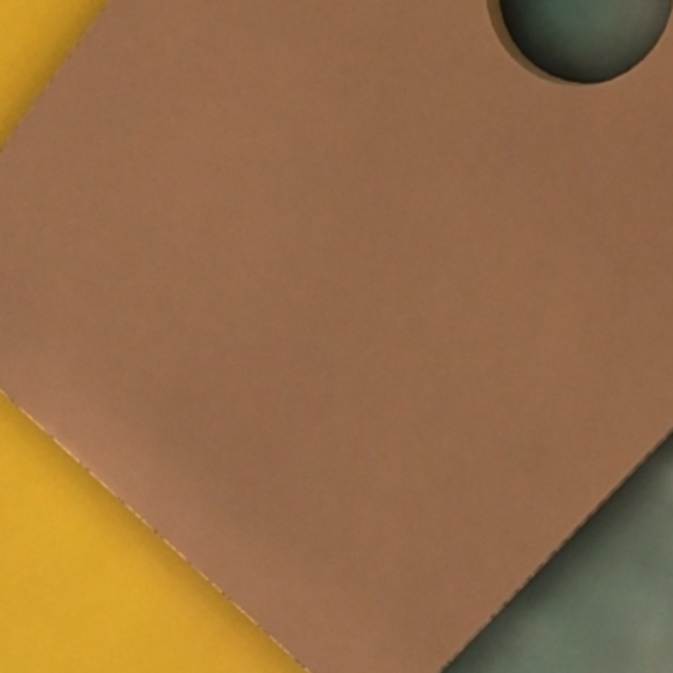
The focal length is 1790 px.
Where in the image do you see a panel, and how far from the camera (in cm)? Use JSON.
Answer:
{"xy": [507, 257], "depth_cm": 25.1}

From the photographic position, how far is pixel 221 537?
27.1cm

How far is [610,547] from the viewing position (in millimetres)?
264

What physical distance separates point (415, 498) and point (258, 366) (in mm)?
30

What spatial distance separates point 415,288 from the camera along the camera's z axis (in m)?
0.256

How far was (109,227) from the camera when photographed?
0.267m

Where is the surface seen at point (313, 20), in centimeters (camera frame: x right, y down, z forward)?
(-0.3, -4.4, 25.3)

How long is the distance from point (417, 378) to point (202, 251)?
0.036 m

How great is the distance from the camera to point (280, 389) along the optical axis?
10.39 inches

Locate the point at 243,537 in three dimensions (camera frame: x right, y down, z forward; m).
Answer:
(-0.014, 0.030, 0.270)

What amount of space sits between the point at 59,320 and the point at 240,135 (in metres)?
0.040

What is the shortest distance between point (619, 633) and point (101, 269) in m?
0.094

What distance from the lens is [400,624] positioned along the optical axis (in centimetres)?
26.5

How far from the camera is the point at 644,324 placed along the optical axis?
0.247 meters

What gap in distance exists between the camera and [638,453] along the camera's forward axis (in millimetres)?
251
